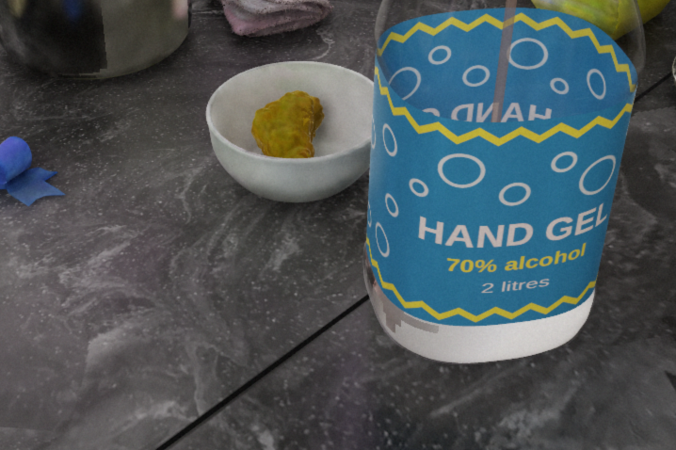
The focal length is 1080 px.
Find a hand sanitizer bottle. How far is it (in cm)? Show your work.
Position in the image: (463, 62)
Edges: (372, 117), (627, 129)
Size in the image = sqrt((627 - 372)^2 + (129 - 117)^2) = 255 px
Real size ≈ 11.7 cm
Distance = focal length * real size / size in the image = 1080 * 11.7 / 255 = 49.6 cm
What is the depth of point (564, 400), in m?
0.548
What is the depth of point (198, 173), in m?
0.717
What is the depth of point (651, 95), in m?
0.778
